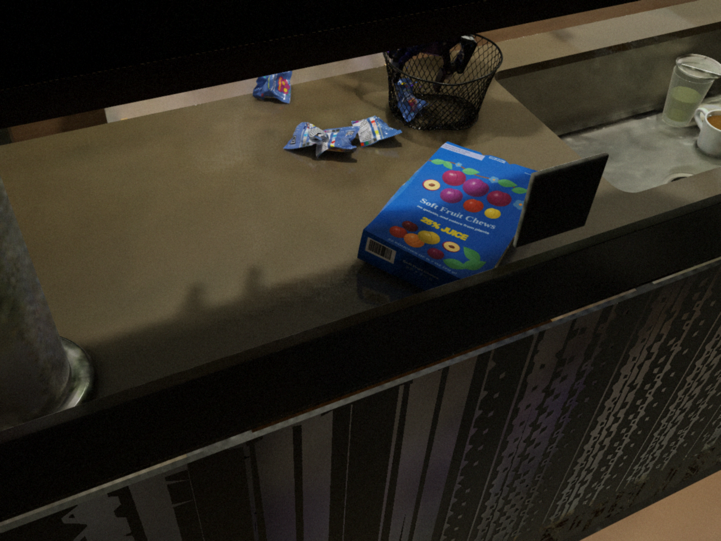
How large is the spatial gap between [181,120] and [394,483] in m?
0.675

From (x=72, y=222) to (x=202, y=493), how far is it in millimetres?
426

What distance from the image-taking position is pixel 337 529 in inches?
44.09

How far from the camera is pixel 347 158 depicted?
1.173 m

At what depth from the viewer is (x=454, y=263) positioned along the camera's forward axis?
0.933 meters

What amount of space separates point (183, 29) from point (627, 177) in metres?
1.180

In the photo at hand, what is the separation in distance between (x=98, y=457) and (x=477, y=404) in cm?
54.2

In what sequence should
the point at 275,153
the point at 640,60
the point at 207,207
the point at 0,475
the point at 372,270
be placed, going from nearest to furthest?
the point at 0,475 < the point at 372,270 < the point at 207,207 < the point at 275,153 < the point at 640,60

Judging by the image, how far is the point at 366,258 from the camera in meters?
0.983

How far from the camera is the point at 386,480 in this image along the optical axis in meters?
1.100

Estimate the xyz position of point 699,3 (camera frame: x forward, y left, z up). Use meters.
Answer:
(1.635, -0.751, 0.590)

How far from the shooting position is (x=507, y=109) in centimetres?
129.5

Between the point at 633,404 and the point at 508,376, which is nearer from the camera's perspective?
the point at 508,376

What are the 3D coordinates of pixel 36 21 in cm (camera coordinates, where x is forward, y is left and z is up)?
(45.1, 19.8, 15.2)

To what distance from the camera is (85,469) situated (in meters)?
0.743

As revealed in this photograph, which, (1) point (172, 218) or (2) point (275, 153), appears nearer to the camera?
(1) point (172, 218)

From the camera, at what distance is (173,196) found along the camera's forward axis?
42.80 inches
